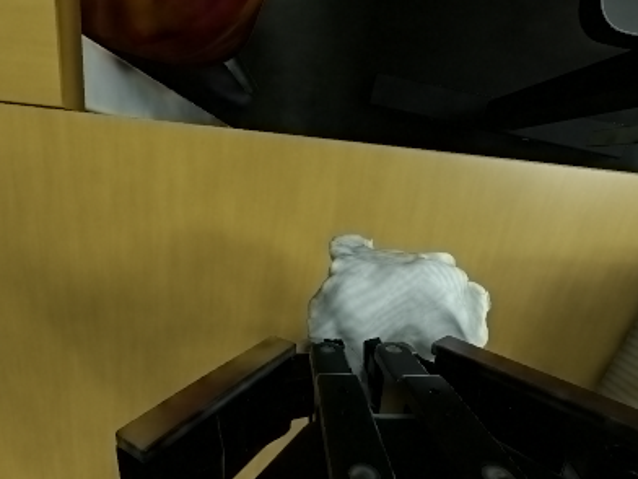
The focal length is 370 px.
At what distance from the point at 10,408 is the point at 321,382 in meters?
0.35

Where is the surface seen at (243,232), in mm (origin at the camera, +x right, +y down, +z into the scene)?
(-57, -3, 264)

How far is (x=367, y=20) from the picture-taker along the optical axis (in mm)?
946

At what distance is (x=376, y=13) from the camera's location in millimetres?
945

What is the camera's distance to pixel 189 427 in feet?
0.25

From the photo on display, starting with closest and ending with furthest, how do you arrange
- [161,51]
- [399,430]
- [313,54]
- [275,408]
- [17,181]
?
[399,430]
[275,408]
[17,181]
[161,51]
[313,54]

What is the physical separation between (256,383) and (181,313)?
0.648 ft

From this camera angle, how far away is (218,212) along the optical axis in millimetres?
261

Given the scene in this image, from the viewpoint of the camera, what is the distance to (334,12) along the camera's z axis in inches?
36.94

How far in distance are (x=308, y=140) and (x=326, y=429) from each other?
0.21m

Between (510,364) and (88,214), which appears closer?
(510,364)

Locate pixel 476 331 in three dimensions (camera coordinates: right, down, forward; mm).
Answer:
(57, 36, 141)

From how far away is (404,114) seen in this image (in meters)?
0.99

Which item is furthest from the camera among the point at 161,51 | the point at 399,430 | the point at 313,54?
the point at 313,54

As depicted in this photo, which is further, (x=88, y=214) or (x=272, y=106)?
(x=272, y=106)

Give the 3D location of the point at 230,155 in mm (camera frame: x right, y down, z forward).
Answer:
(-63, -55, 254)

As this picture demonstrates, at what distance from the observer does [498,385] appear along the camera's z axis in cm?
10.8

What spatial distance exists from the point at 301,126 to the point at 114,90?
0.69 m

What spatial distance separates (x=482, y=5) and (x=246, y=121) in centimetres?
59.2

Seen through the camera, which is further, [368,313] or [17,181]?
[17,181]

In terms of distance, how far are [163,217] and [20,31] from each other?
144mm

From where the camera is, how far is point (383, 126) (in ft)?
3.25

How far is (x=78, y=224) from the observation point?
0.839ft
